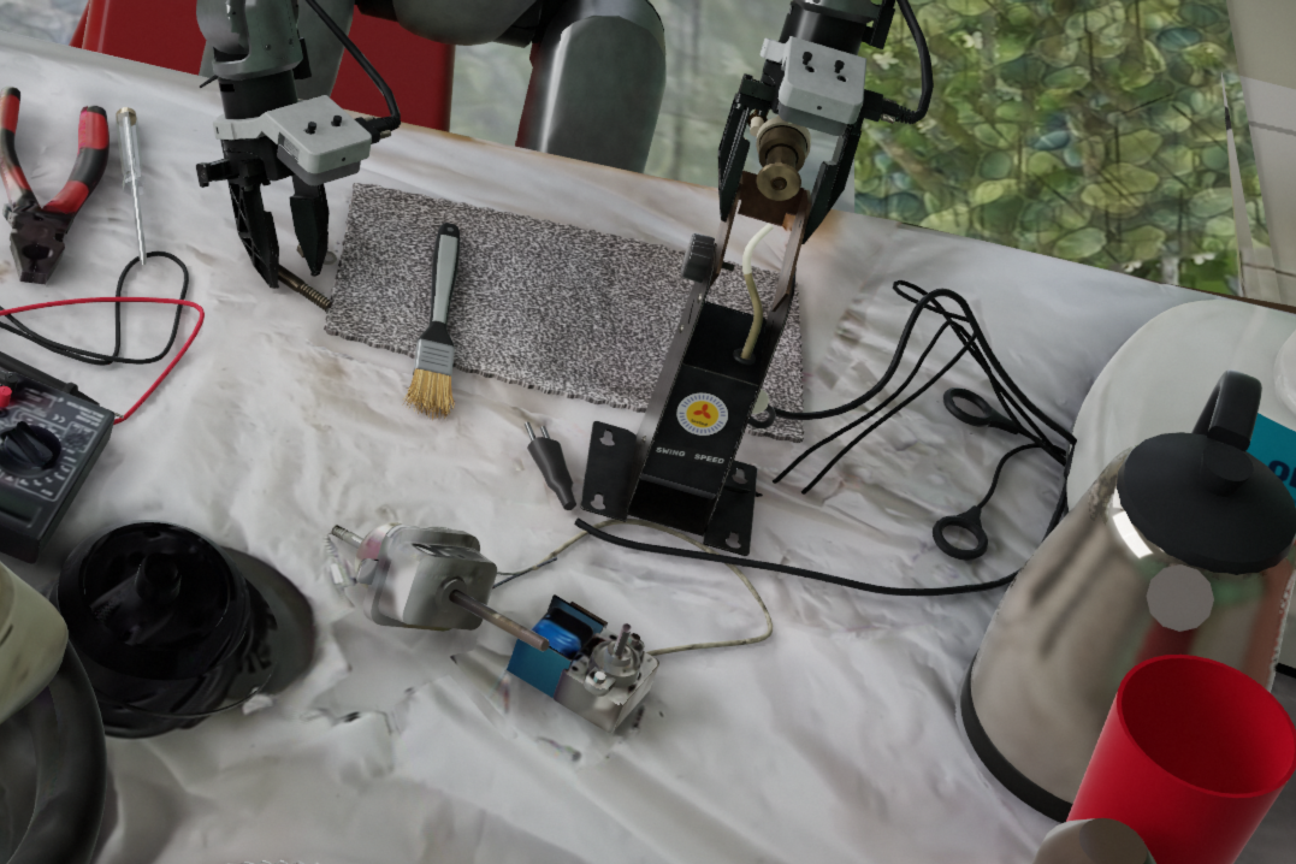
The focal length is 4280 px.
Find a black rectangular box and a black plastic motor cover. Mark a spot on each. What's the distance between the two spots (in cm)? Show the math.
Black rectangular box: pixel (727, 342), depth ≈ 268.9 cm
Black plastic motor cover: pixel (158, 607), depth ≈ 254.4 cm
Offset across the image ≈ 38.2 cm
Depth offset = 268.9 − 254.4 = 14.5 cm
Total distance = √(offset across the image² + depth offset²) = √(38.2² + 14.5²) = 40.9 cm
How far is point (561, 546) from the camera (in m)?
2.71
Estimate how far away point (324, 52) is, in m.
3.05
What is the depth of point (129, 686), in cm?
252.5
